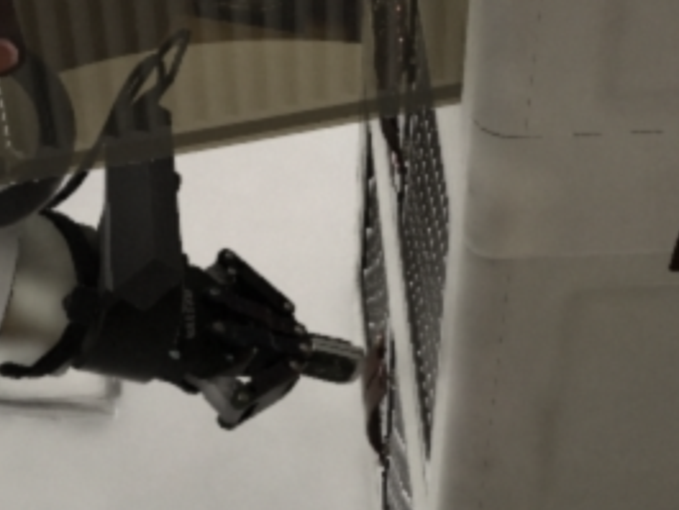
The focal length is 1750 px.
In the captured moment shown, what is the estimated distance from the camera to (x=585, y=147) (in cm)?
65.0

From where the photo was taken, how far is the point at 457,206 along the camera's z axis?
70.7 centimetres

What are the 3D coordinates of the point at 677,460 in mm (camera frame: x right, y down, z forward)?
(153, 93, 800)

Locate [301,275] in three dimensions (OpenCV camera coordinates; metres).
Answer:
(-0.031, 0.016, 1.402)

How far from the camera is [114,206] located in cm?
94.6

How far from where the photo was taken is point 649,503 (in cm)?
82.4

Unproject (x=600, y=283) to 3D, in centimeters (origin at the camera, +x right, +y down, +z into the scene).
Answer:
(10.4, 1.1, 70.5)

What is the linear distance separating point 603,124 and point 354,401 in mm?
697

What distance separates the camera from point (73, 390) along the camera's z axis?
129.2 centimetres

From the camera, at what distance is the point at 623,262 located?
2.286ft

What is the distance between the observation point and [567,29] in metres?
0.608

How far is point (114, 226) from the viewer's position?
0.935 m

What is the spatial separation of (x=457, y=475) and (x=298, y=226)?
65.9cm

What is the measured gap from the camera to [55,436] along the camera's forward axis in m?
1.286
